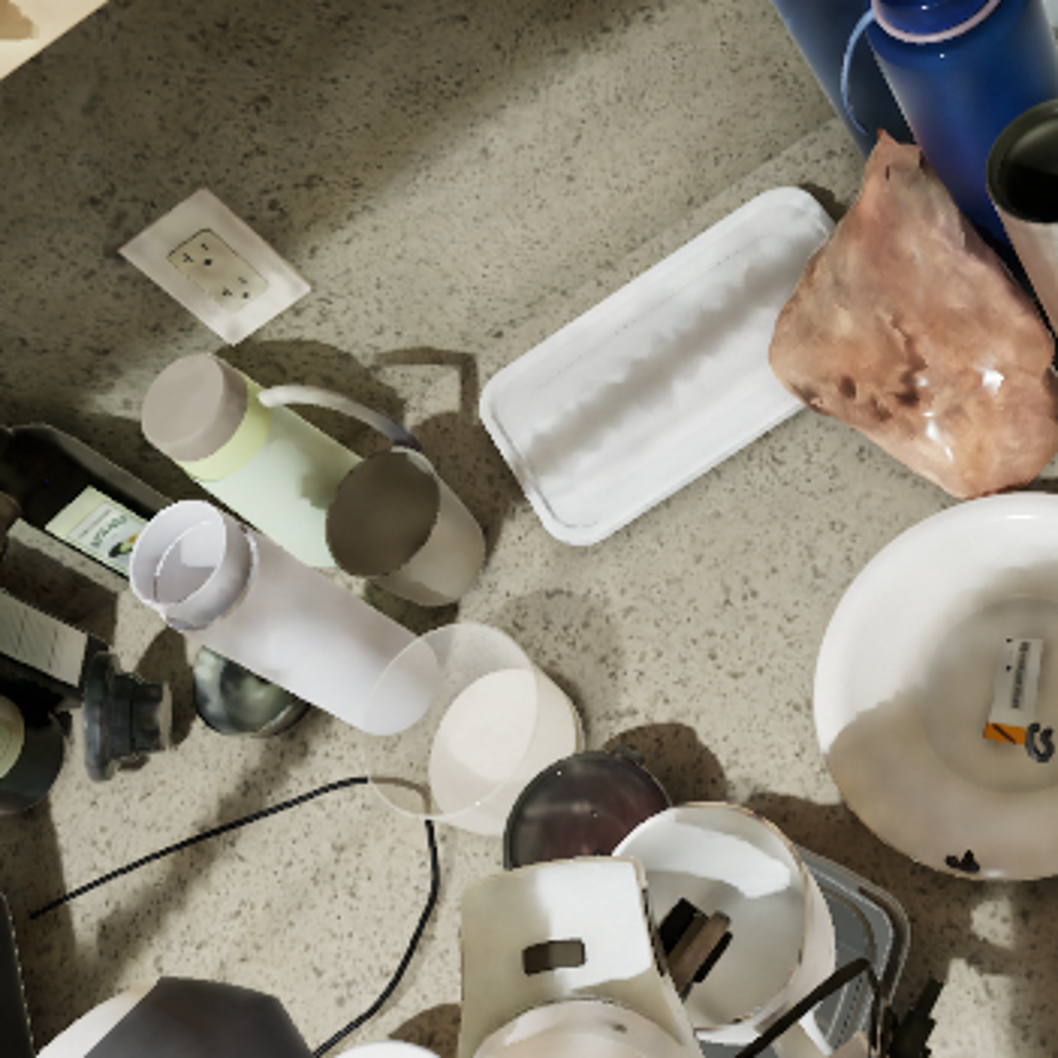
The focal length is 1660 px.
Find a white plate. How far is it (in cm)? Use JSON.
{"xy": [908, 634], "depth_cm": 98.7}
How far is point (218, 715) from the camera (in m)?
1.178
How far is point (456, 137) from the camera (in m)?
1.076
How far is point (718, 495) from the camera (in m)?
1.104
